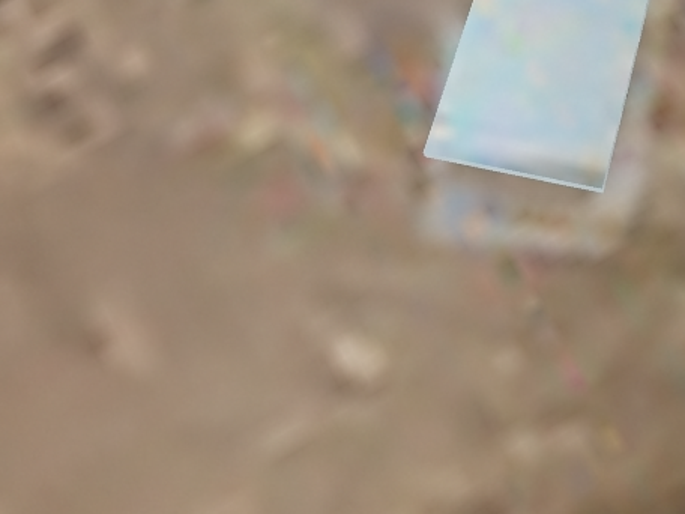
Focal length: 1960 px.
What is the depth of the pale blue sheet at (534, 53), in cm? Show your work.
Real size ≈ 2.8 cm
Edges: (464, 30), (629, 84)
Size in pixels = sqrt((629 - 464)^2 + (84 - 30)^2) = 174 px
Depth = focal length * real size / size in pixels = 1960 * 2.8 / 174 = 31.5 cm
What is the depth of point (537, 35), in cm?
30.7
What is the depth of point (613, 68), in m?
0.304
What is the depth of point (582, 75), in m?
0.304
